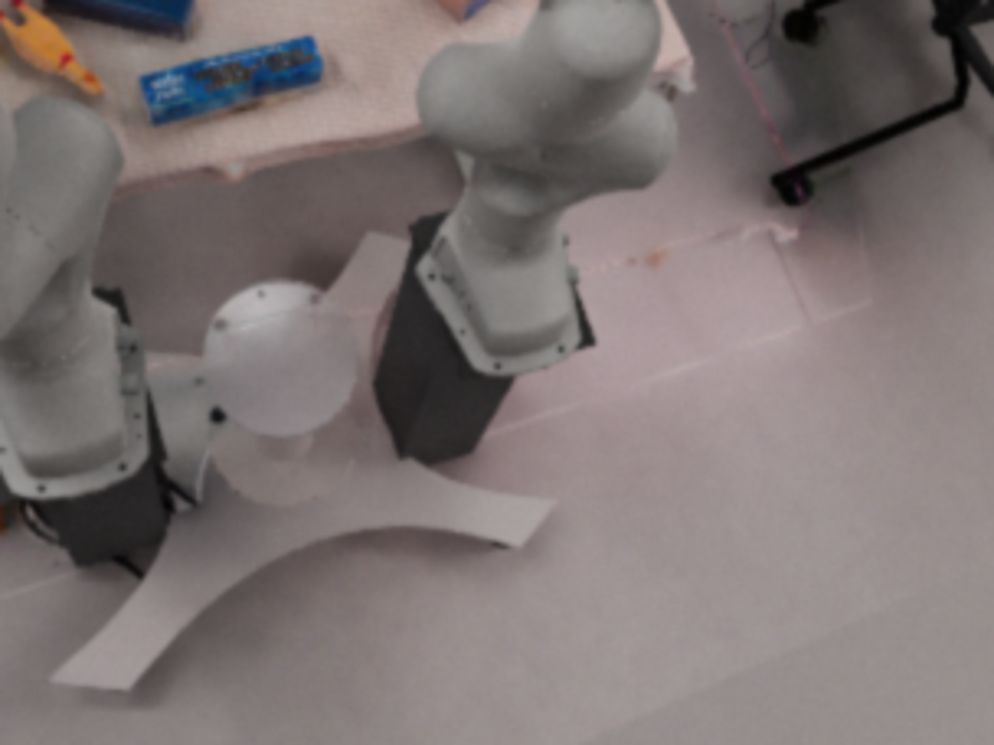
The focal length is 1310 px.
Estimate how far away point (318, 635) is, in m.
2.06
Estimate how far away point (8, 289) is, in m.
1.05
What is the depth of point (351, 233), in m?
2.31
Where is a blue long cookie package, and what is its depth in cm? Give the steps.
Position in the image: (279, 66)
Edges: (143, 102), (319, 54)
Apparent size = sqrt((319 - 143)**2 + (102 - 54)**2) = 182 px
Actual size ~ 20.9 cm
Distance from the camera = focal length * actual size / apparent size = 1310 * 20.9 / 182 = 150.4 cm
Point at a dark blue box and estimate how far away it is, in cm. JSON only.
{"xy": [102, 1], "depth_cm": 151.9}
